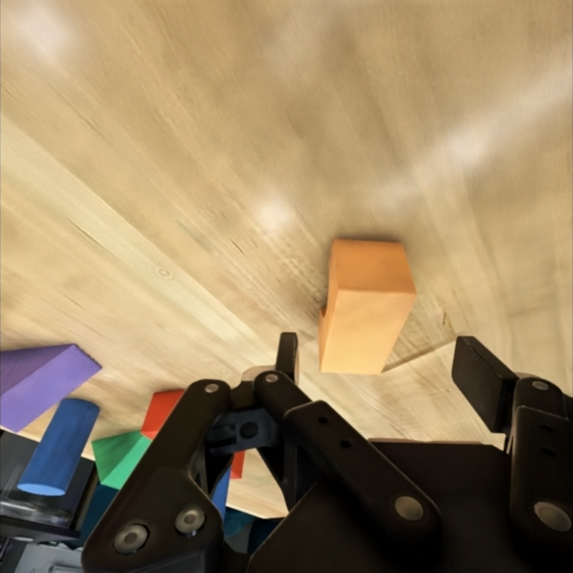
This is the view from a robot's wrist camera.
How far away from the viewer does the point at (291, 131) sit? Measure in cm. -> 14.8 cm.
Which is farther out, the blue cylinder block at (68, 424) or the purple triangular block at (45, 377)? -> The blue cylinder block.
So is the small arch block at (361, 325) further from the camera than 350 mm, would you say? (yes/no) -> No.
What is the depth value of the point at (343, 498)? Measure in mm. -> 72 mm.
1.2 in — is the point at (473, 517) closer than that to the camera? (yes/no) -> No.
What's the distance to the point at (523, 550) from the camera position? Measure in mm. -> 62 mm.
